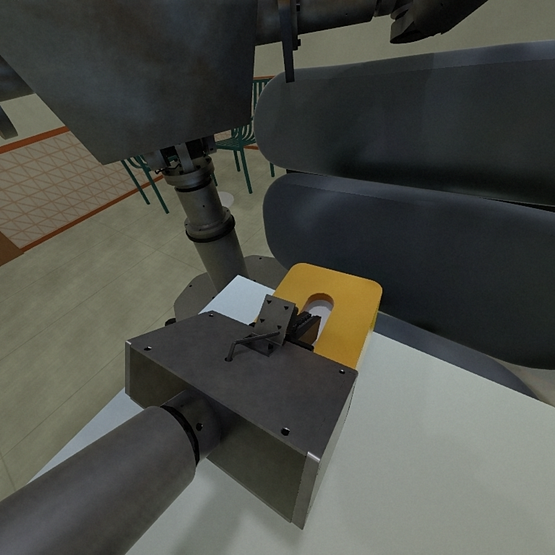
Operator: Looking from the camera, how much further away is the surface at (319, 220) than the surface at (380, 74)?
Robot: roughly 20.6 cm
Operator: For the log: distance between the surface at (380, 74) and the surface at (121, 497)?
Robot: roughly 63.1 cm
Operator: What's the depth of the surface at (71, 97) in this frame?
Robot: roughly 32.2 cm
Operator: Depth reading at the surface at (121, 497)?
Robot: roughly 9.0 cm
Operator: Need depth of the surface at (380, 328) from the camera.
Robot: roughly 71.4 cm
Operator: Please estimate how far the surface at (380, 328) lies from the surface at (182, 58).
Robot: roughly 71.6 cm
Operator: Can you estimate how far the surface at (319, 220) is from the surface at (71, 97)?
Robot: roughly 51.6 cm
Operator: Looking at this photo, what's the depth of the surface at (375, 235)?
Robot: roughly 58.0 cm
